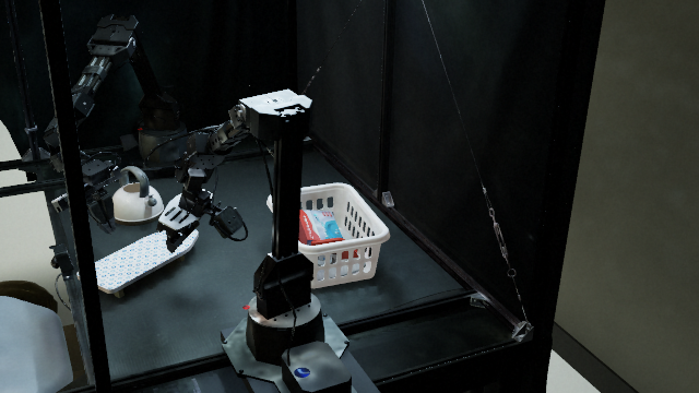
Input: How far does the spot at pixel (x=472, y=309) lie from the point of view of this shot? Answer in feet.
Output: I'd estimate 5.0 ft.
Input: So how far away from us is the white plastic basket at pixel (x=341, y=191) in this picture? Answer in feet.
Output: Maybe 5.8 ft.
Input: What's the distance from my viewpoint to the white kettle at pixel (x=128, y=202)? Answer in feet.
Output: The white kettle at pixel (x=128, y=202) sits about 5.9 ft away.
Input: For this image, determine the depth of the spot at pixel (x=382, y=268). Answer in feet.
Output: Depth: 5.5 ft.
Input: What's the range from the camera to the spot at pixel (x=663, y=386)? Answer in feet.
Output: Approximately 7.3 ft.
Input: How far is the white kettle at pixel (x=128, y=202) to the spot at pixel (x=335, y=55)? Answer in feet.
Output: approx 2.2 ft
Input: In the actual world, the white plastic basket at pixel (x=341, y=191) is how far from the spot at pixel (x=654, y=141)? Answer in feet.
Output: Roughly 3.0 ft.
